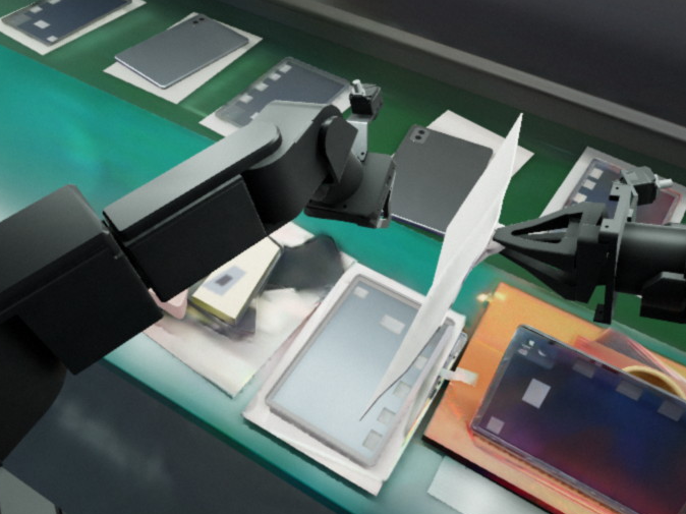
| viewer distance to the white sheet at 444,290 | 610mm |
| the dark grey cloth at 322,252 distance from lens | 994mm |
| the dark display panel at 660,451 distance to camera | 717mm |
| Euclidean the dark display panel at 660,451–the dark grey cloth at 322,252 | 530mm |
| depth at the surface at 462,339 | 915mm |
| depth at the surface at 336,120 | 527mm |
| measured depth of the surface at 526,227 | 537mm |
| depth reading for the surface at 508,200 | 1141mm |
